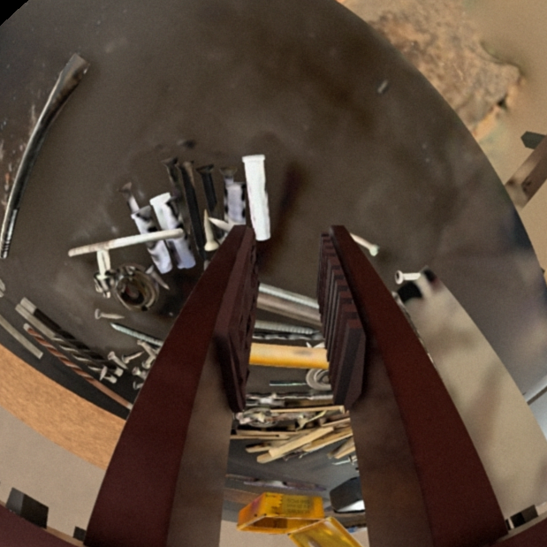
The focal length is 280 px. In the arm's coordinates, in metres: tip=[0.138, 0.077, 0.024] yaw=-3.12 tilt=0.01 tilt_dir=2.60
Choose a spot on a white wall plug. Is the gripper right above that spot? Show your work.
White wall plug: pixel (156, 246)
Spot straight below the gripper: (286, 208)
Offset right in the picture ≈ -0.062 m
Offset up in the picture ≈ -0.014 m
Picture right, in the arm's axes = (cos(yaw), sin(yaw)) = (cos(-3.12), sin(-3.12)) = (-1.000, -0.022)
Picture up, in the arm's axes = (-sin(yaw), cos(yaw)) = (0.022, -1.000)
Move = offset right * picture right + offset up * picture up = -0.062 * (-1.000, -0.022) + (-0.014) * (0.022, -1.000) = (0.062, 0.015) m
New position = tip + move = (0.138, 0.077) + (0.062, 0.015) = (0.200, 0.092) m
Length of the move = sqrt(0.062^2 + 0.015^2) = 0.064 m
Lined up (within 0.02 m)? 0.064 >= 0.02, so no
